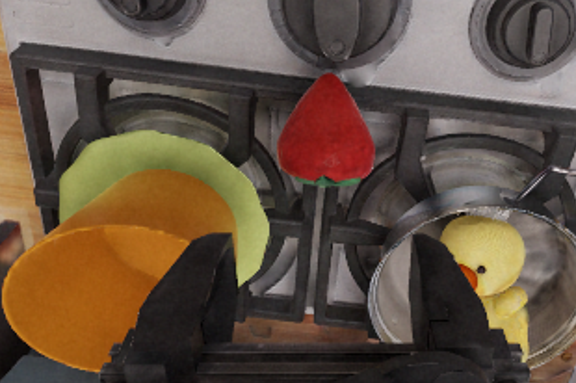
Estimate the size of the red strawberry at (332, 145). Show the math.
Real size ≈ 3.9 cm
Edge pixels: (295, 108), (364, 177)
Size in the image = √((364 - 295)² + (177 - 108)²) = 98 px
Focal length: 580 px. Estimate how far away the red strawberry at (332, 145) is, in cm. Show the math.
Distance = focal length · real size / size in the image = 580 · 3.9 / 98 = 23.1 cm
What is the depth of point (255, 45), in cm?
24.9
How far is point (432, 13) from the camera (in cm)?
23.8
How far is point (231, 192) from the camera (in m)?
0.259
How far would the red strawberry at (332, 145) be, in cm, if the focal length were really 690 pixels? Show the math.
Distance = focal length · real size / size in the image = 690 · 3.9 / 98 = 27.5 cm
